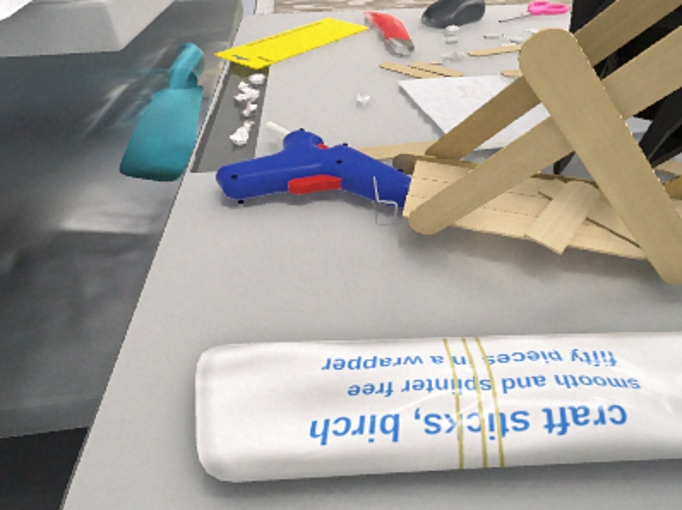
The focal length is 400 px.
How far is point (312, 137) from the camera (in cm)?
28.4
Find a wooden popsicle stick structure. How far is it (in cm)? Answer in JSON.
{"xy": [520, 187], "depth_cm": 23.7}
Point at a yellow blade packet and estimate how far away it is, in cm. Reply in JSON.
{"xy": [285, 50], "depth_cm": 49.7}
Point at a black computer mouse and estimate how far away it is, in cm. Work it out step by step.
Location: (468, 12)
Edge pixels: (421, 16), (484, 6)
Span in pixels = sqrt((484 - 421)^2 + (16 - 6)^2) = 64 px
Actual span: about 9.1 cm
Depth = focal length * actual span / span in pixels = 400 * 9.1 / 64 = 56.9 cm
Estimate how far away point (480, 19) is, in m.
0.59
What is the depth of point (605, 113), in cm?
15.1
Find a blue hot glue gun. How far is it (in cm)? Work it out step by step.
Location: (252, 178)
Edge pixels: (244, 160), (409, 186)
Span in pixels = sqrt((409 - 244)^2 + (186 - 160)^2) = 167 px
Actual span: about 10.8 cm
Depth = focal length * actual span / span in pixels = 400 * 10.8 / 167 = 25.9 cm
